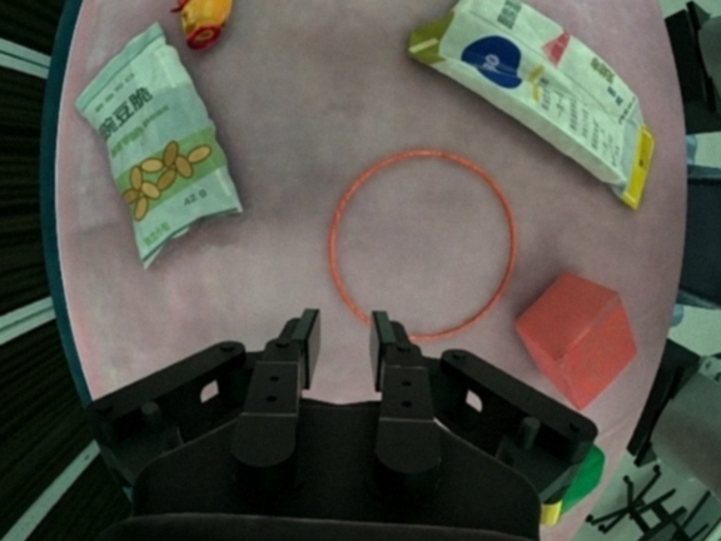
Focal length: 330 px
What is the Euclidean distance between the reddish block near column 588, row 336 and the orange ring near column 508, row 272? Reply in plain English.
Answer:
Straight line: 3.2 in.
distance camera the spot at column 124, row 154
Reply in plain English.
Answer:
Depth: 7.5 in.
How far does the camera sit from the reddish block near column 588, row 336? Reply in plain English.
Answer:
7.2 in, roughly.
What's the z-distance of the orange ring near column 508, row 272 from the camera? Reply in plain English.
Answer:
Close to 9.5 in.
